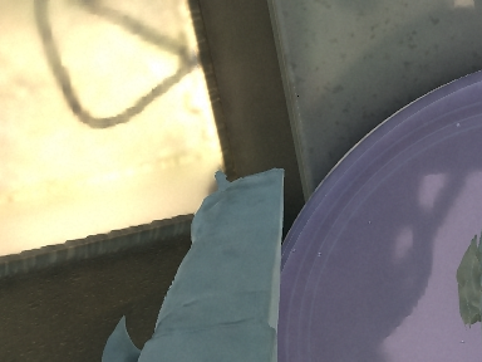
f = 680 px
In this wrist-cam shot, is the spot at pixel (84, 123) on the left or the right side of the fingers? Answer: Left
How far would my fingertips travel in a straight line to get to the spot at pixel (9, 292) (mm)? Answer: ~328 mm
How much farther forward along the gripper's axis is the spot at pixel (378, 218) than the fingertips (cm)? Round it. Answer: ~7 cm
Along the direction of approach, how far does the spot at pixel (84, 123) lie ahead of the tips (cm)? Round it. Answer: ~24 cm
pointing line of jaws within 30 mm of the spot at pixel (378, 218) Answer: No
